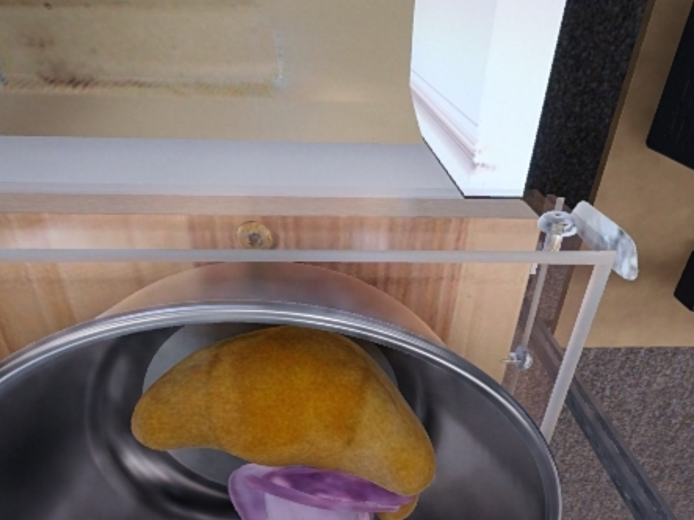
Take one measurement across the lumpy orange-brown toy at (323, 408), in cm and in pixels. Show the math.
True span: about 4.2 cm
Edge pixels: (230, 497), (374, 361)
Apparent span = sqrt((374 - 230)^2 + (497 - 361)^2) = 198 px
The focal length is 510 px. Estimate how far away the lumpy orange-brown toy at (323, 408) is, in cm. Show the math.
Depth = focal length * true span / apparent span = 510 * 4.2 / 198 = 10.8 cm
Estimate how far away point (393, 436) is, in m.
0.095
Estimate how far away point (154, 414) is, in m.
0.099
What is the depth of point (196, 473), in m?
0.146
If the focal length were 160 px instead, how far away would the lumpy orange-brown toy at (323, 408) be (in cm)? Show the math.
Depth = focal length * true span / apparent span = 160 * 4.2 / 198 = 3.4 cm
